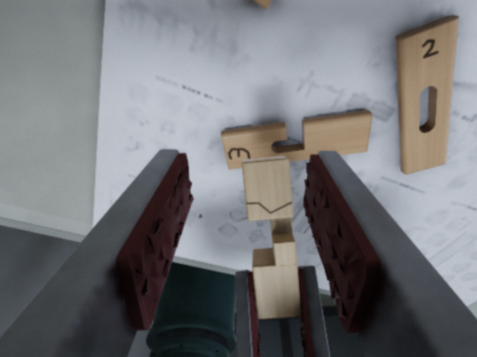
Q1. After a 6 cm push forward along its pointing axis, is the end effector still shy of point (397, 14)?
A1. Yes.

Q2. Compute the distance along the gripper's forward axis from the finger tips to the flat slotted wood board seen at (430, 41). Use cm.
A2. 8.6

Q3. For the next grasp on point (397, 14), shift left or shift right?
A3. right

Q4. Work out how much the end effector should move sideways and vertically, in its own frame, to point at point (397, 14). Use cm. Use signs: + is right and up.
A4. (7.5, 4.6)

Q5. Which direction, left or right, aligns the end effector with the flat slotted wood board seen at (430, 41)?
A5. right

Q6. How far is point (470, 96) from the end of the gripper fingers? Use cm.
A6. 16.9

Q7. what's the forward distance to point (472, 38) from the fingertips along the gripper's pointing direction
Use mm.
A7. 95

